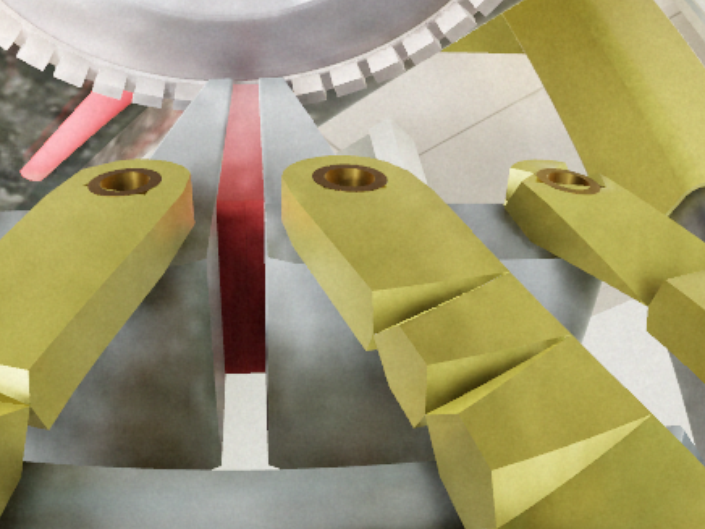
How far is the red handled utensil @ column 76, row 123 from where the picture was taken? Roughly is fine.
approximately 13 cm

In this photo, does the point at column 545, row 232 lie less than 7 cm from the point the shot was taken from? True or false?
true

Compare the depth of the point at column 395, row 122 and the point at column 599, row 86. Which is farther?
the point at column 395, row 122

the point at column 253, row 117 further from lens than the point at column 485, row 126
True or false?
false

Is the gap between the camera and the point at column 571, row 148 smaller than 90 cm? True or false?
false

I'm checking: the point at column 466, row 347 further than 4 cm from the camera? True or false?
false

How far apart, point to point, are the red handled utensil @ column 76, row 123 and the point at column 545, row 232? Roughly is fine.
approximately 13 cm

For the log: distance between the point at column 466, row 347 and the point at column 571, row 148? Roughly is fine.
approximately 193 cm

